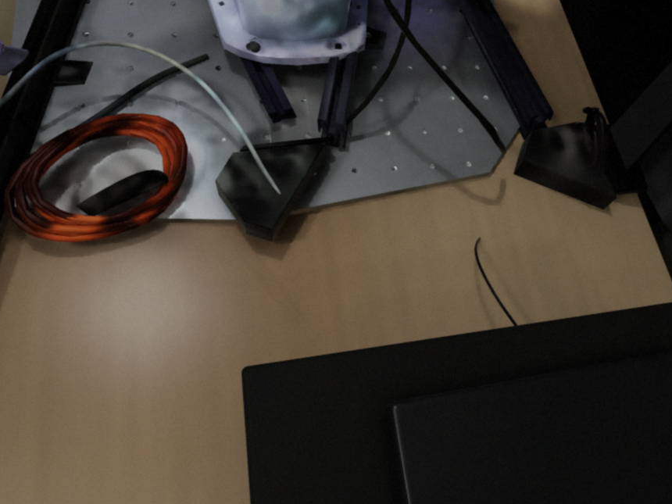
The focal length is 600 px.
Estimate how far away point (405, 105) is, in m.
0.63
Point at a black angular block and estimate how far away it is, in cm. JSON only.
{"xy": [292, 180], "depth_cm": 51.7}
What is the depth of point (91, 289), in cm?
48.3
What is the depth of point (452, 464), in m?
0.38
